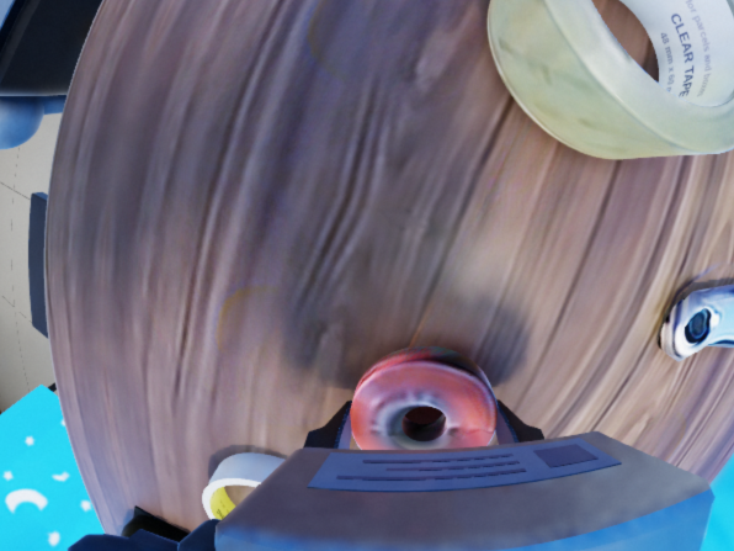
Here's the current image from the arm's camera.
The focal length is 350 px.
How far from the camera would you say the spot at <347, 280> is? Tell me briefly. Depth: 6.3 in.
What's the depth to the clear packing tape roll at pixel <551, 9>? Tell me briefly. About 2.7 in from the camera.
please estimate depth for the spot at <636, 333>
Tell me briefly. It's roughly 5.9 in from the lens.
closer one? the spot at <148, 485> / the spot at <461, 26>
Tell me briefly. The spot at <461, 26> is the nearer one.
